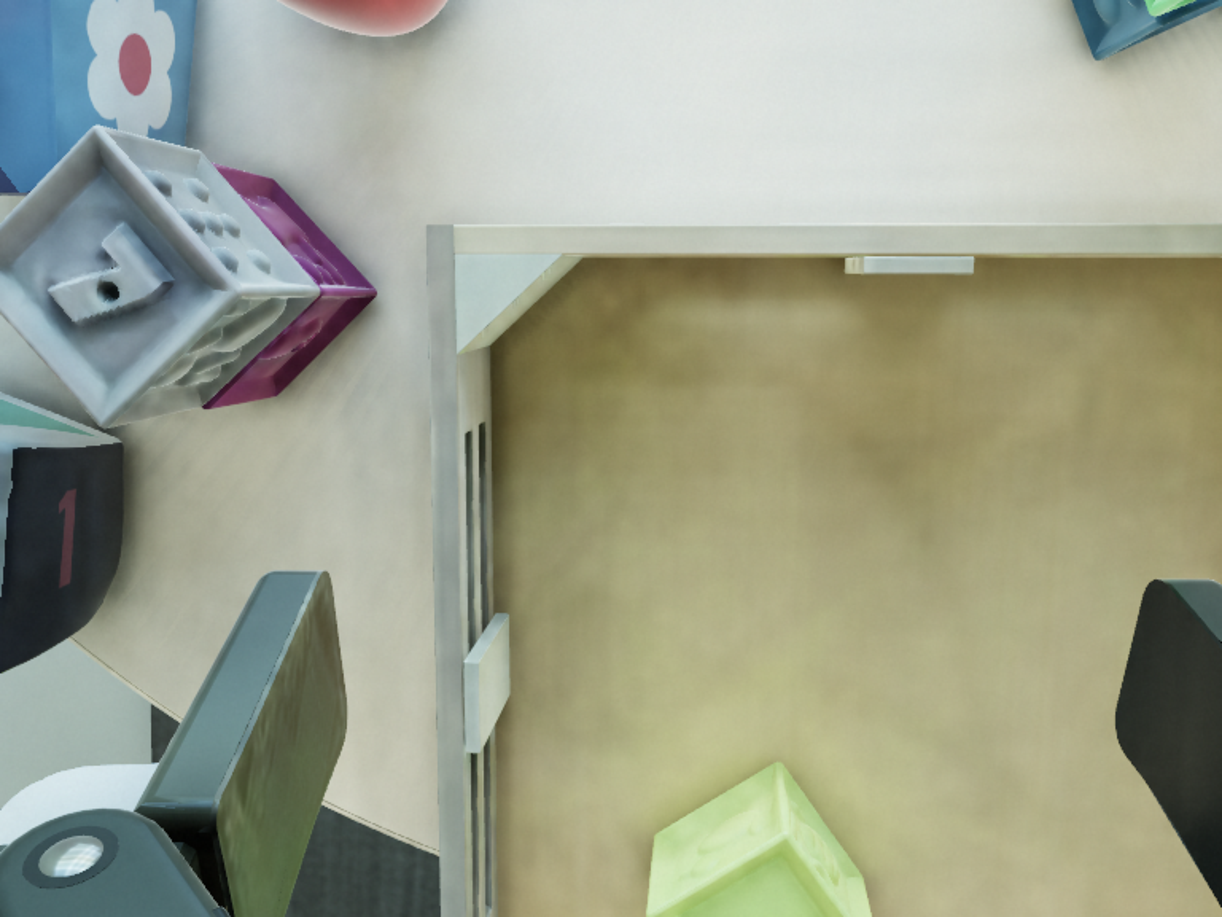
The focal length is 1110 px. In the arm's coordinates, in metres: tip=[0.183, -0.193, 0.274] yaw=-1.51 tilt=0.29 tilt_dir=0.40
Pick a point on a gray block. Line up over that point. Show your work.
Gray block: at (175, 249)
Spot straight below the gripper: (722, 382)
Gap right in the picture ≈ -0.138 m
Gap up in the picture ≈ 0.041 m
Picture right, in the arm's axes = (cos(yaw), sin(yaw)) = (cos(-1.51), sin(-1.51)) = (0.061, -0.998)
Picture up, in the arm's axes = (-sin(yaw), cos(yaw)) = (0.998, 0.061)
Move = gap right × picture right + gap up × picture up = -0.138 × (0.061, -0.998) + 0.041 × (0.998, 0.061) = (0.033, 0.140) m
Goal = tip + move = (0.183, -0.193) + (0.033, 0.140) = (0.216, -0.053) m
Length of the move = √(0.033² + 0.140²) = 0.144 m
Lined up already (within 0.02 m)? 0.144 ≥ 0.02, so no
